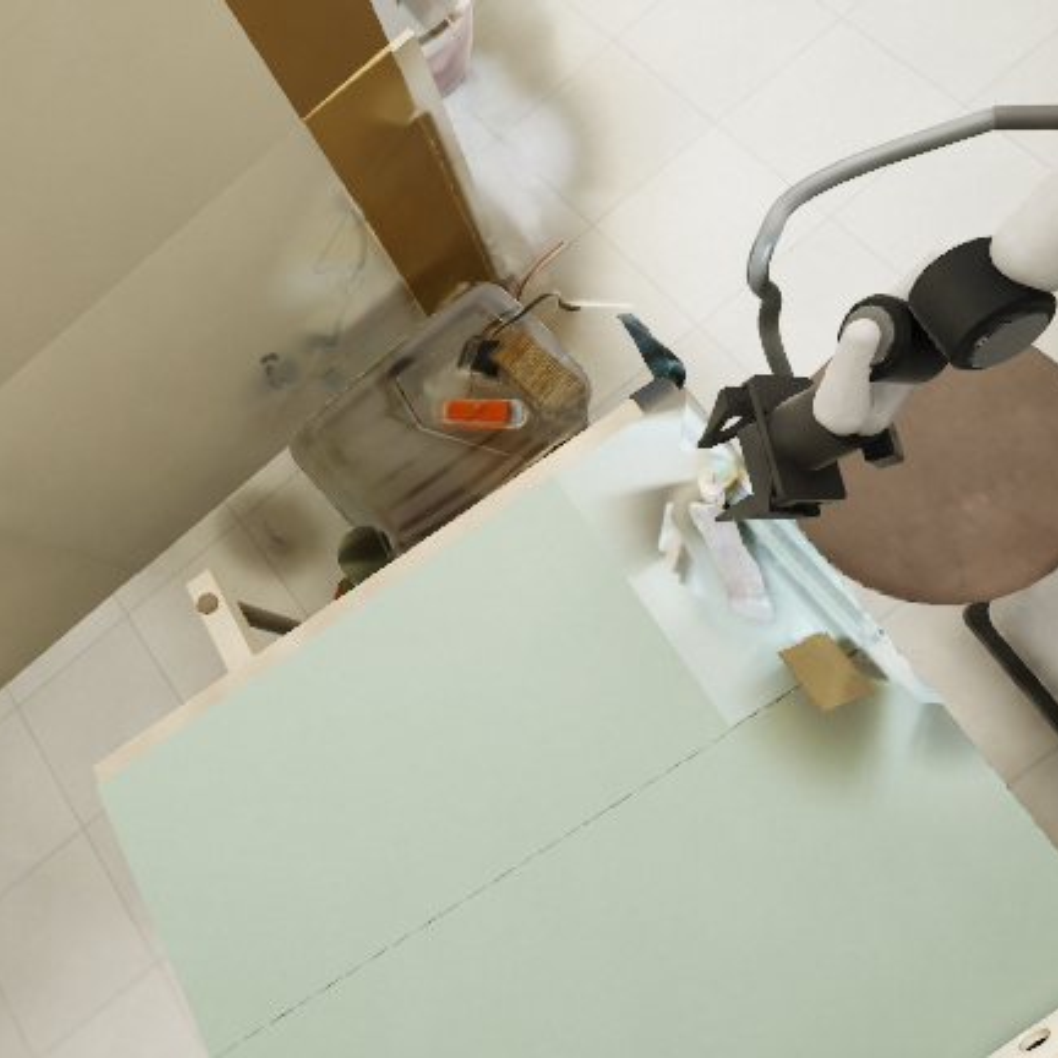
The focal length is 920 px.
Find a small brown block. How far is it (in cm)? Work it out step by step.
Location: (816, 669)
Edges: (802, 642), (849, 700)
Size in pixels = √((849 - 802)² + (700 - 642)²) = 75 px
Real size ≈ 5.9 cm
Distance = focal length × real size / size in pixels = 920 × 5.9 / 75 = 72.4 cm
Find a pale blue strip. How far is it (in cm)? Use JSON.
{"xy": [809, 569], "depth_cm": 78.7}
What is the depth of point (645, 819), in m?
0.778
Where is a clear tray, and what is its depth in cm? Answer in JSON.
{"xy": [451, 358], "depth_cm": 157.6}
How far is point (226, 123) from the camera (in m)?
1.192
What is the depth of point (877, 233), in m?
1.661
